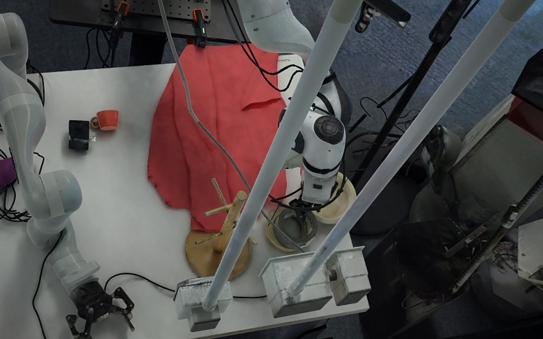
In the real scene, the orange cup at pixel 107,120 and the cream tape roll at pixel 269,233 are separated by 0.5 m, point to point.
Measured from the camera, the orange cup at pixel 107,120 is 2.0 m away.
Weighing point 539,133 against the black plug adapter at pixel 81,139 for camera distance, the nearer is the black plug adapter at pixel 81,139.
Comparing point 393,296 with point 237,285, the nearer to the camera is point 237,285.
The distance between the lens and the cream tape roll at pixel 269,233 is 2.0 m.
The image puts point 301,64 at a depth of 2.3 m.
